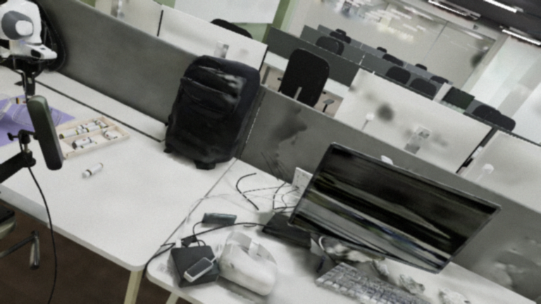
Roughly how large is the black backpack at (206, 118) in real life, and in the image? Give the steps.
Physical size ≈ 47.4 cm
Edge pixels: (191, 160), (228, 59)
Size in the image = √((228 - 191)² + (160 - 59)²) = 108 px
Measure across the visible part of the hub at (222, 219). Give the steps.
Physical size ≈ 12.1 cm
Edge pixels: (203, 218), (235, 220)
Size in the image = √((235 - 203)² + (220 - 218)²) = 32 px
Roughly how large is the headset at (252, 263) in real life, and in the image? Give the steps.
Physical size ≈ 18.3 cm
Edge pixels: (222, 249), (276, 275)
Size in the image = √((276 - 222)² + (275 - 249)²) = 60 px
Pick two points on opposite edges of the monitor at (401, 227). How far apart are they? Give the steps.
Physical size ≈ 61.2 cm
Edge pixels: (305, 187), (459, 252)
Size in the image = √((459 - 305)² + (252 - 187)²) = 167 px
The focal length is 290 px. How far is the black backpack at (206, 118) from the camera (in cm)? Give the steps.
Distance from the camera = focal length · physical size / size in the image = 290 · 47.4 / 108 = 127.3 cm
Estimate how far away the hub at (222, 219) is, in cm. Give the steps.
Distance from the camera = focal length · physical size / size in the image = 290 · 12.1 / 32 = 109.7 cm
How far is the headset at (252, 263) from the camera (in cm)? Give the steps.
Distance from the camera = focal length · physical size / size in the image = 290 · 18.3 / 60 = 88.5 cm
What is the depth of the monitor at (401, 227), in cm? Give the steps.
Distance from the camera = focal length · physical size / size in the image = 290 · 61.2 / 167 = 106.3 cm
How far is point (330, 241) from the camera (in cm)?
120.5
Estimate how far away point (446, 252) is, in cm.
105.2
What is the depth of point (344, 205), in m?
1.010
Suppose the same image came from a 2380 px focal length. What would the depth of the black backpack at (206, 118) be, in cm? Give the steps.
Distance from the camera = focal length · physical size / size in the image = 2380 · 47.4 / 108 = 1044.6 cm
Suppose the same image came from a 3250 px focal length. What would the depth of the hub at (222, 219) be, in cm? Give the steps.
Distance from the camera = focal length · physical size / size in the image = 3250 · 12.1 / 32 = 1228.9 cm
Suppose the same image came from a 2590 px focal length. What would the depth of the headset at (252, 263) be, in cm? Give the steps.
Distance from the camera = focal length · physical size / size in the image = 2590 · 18.3 / 60 = 790.0 cm
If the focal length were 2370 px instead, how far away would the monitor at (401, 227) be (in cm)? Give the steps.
Distance from the camera = focal length · physical size / size in the image = 2370 · 61.2 / 167 = 868.5 cm
